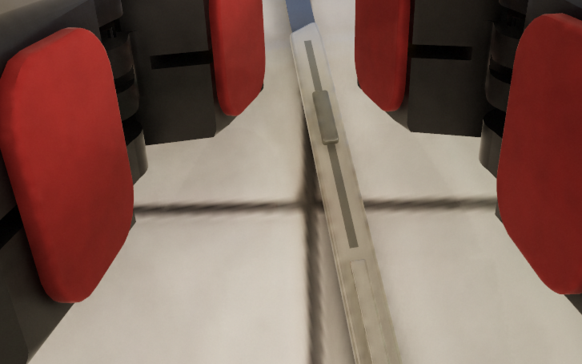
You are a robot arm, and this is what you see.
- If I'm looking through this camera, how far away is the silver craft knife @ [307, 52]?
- About 18.9 centimeters from the camera.
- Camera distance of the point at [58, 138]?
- Roughly 6.9 centimeters.
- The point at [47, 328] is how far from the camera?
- Around 7.3 centimeters.
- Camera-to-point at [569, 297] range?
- The depth is 7.6 centimeters.
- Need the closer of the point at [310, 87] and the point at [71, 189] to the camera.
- Pretty sure it's the point at [71, 189].
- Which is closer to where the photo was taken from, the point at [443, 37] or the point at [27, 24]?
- the point at [27, 24]
